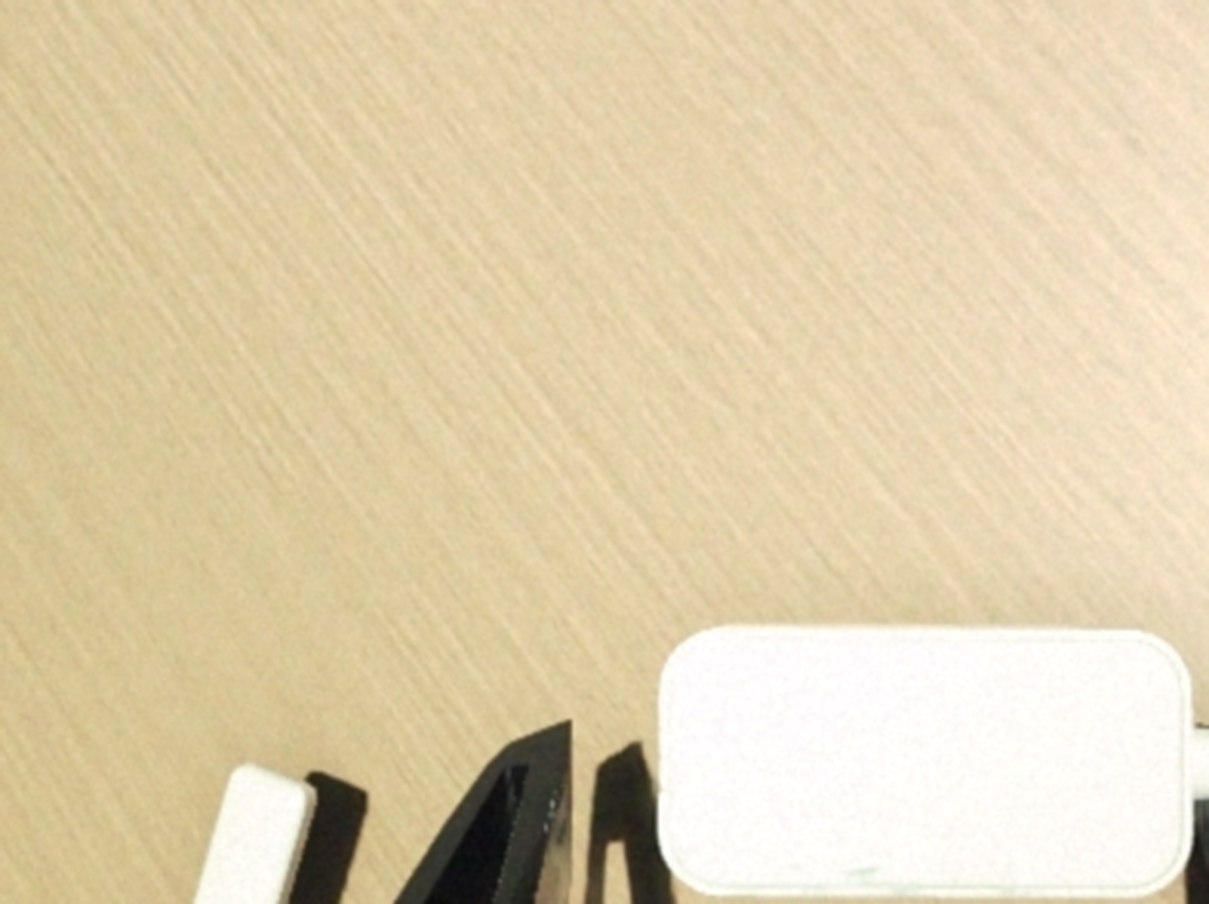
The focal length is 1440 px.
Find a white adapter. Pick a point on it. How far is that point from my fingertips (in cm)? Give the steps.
Where the fingertips would meet: at (883, 763), depth ≈ 17.6 cm
White adapter: at (899, 797), depth ≈ 15.0 cm
Forward = object depth − fingertip depth = 15.0 − 17.6 = -2.6 cm
Right of the fingertips ≈ 0.0 cm
Down from the fingertips ≈ 0.0 cm
Total distance = √(forward² + right² + down²) = √((-2.6)² + 0.0² + 0.0²) = 2.6 cm
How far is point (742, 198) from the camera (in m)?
0.210
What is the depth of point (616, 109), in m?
0.217
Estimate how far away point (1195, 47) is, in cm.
18.8
